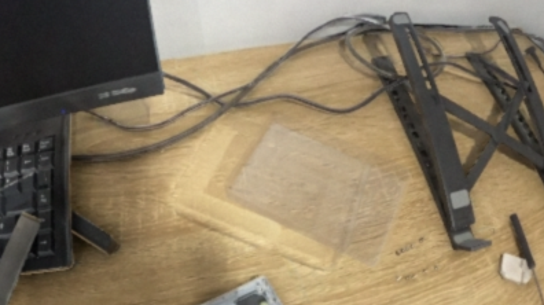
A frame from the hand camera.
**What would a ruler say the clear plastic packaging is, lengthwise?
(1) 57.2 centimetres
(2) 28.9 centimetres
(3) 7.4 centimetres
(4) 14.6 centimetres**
(4) 14.6 centimetres

